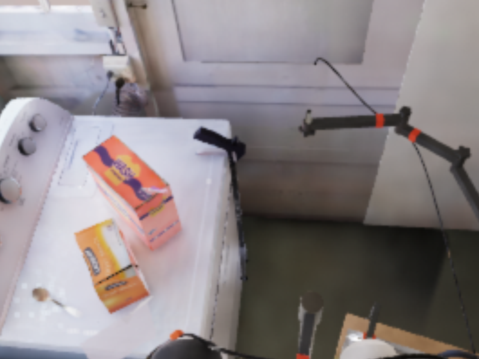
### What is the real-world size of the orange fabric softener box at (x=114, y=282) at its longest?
The maximum extent of the orange fabric softener box at (x=114, y=282) is roughly 0.21 meters.

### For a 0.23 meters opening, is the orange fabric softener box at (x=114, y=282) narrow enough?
yes

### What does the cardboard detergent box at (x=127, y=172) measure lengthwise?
The maximum extent of the cardboard detergent box at (x=127, y=172) is roughly 0.31 meters.

